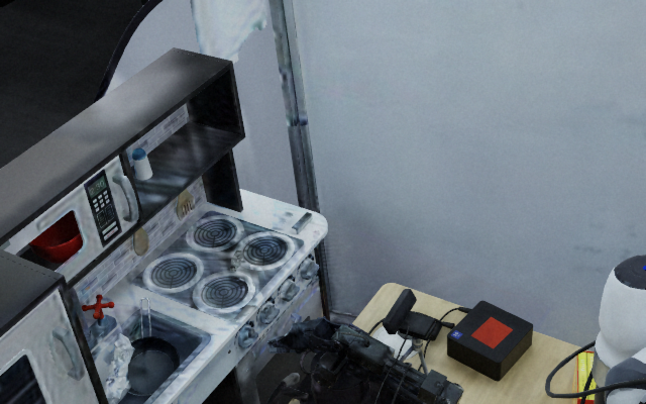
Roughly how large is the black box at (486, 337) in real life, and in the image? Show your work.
Real size ≈ 12.4 cm
Opposite edges: (458, 323), (521, 356)
Size in the image = √((521 − 458)² + (356 − 323)²) = 71 px
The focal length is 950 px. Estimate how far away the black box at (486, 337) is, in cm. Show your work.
Depth = focal length × real size / size in the image = 950 × 12.4 / 71 = 165.9 cm
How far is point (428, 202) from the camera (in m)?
2.288
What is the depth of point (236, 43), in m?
2.866
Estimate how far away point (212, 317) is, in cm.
175.1
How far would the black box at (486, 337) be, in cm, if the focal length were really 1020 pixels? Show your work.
Depth = focal length × real size / size in the image = 1020 × 12.4 / 71 = 178.1 cm
